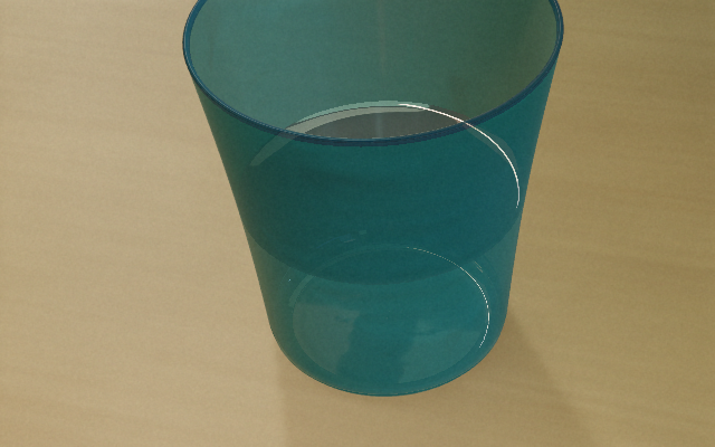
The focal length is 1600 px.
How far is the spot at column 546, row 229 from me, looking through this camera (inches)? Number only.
15.7
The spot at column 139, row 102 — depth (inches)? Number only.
17.6
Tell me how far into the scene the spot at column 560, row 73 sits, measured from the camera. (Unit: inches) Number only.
17.6
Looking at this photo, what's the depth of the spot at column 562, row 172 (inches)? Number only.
16.3
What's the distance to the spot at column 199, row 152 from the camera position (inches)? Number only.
16.9
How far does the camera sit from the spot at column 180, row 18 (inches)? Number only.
18.9
